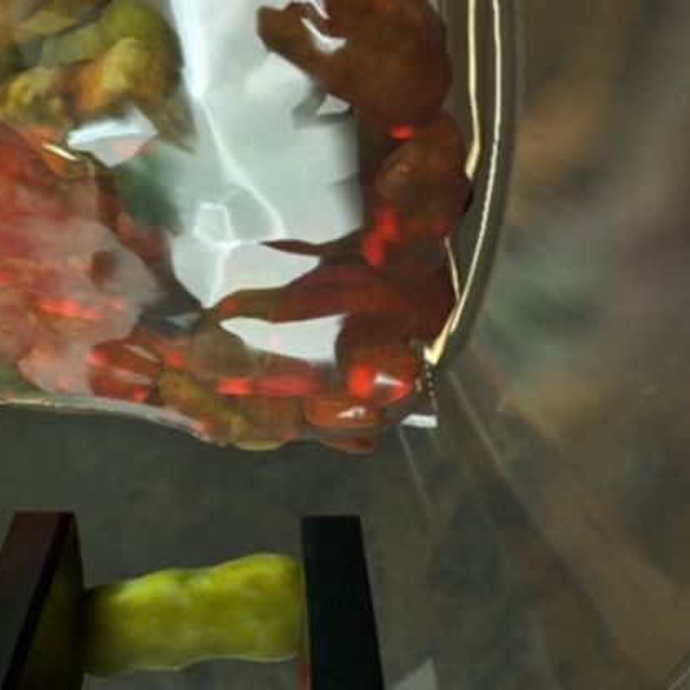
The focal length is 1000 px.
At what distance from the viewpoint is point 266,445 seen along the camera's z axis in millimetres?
184

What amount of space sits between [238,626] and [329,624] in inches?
0.84

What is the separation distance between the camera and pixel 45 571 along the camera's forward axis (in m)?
0.10

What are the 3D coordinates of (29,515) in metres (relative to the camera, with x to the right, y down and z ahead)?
(-0.036, 0.019, 0.110)

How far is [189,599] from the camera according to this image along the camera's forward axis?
4.41 inches

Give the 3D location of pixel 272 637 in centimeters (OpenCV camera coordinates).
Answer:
(-0.8, 3.4, 11.4)

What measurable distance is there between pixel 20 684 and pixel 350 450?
0.346ft

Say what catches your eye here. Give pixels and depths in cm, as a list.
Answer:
- loose gummy candy (176, 632): 11.2 cm

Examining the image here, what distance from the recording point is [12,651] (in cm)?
9.0

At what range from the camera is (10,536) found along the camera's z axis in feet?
0.35

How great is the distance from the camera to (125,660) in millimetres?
113

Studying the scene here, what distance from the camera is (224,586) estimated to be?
0.11m

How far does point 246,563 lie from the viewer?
0.374ft
